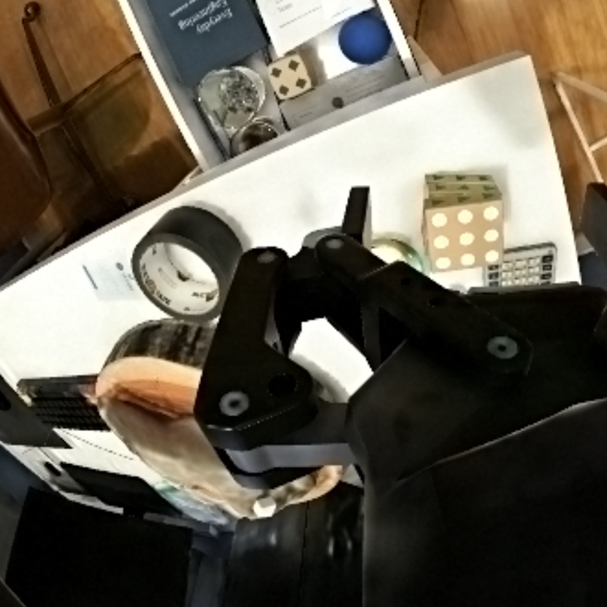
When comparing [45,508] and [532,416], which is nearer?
[532,416]

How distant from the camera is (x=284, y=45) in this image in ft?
1.477

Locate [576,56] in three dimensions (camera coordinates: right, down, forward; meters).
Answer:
(0.675, -0.603, 0.756)

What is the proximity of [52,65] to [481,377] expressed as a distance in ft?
4.859

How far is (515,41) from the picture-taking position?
77.6 cm

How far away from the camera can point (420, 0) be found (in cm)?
76.4

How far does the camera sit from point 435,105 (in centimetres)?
27.5

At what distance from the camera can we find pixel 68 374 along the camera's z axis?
0.625 metres

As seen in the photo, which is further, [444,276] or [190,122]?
[190,122]

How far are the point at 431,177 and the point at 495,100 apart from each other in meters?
0.079

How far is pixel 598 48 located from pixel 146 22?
3.428 feet

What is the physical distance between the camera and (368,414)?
74 mm

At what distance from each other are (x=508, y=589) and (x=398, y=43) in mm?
498

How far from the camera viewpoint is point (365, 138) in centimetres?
30.3

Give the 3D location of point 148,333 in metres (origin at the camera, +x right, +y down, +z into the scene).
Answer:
(-0.178, 0.041, 0.467)

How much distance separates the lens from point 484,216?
0.880 ft

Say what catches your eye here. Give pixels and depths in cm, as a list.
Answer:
- puzzle cube [457, 245]: 28.8 cm
- black monitor [94, 552]: 77.1 cm
- black cylinder [201, 230]: 35.1 cm

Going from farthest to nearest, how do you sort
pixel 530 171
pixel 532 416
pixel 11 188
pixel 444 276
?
pixel 11 188
pixel 444 276
pixel 530 171
pixel 532 416
